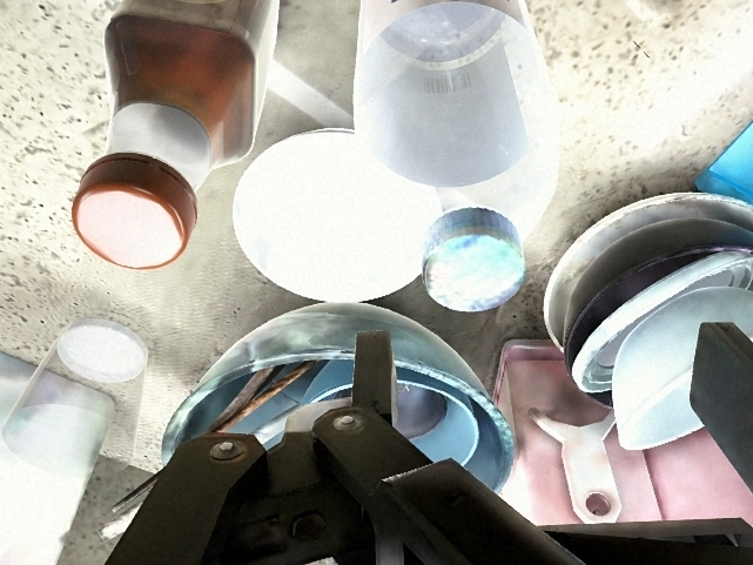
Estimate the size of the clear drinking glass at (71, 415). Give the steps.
Physical span ≈ 12.4 cm
Endpoints: (62, 475), (88, 317)
Span in pixels = √((88 − 62)² + (475 − 317)²) = 160 px
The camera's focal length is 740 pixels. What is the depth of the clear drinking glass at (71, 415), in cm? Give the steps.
Depth = focal length × physical span / span in pixels = 740 × 12.4 / 160 = 57.4 cm
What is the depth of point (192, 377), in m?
0.637
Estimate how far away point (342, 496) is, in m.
0.116
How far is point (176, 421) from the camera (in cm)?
49.9
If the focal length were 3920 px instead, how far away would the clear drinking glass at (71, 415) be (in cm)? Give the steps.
Depth = focal length × physical span / span in pixels = 3920 × 12.4 / 160 = 303.8 cm
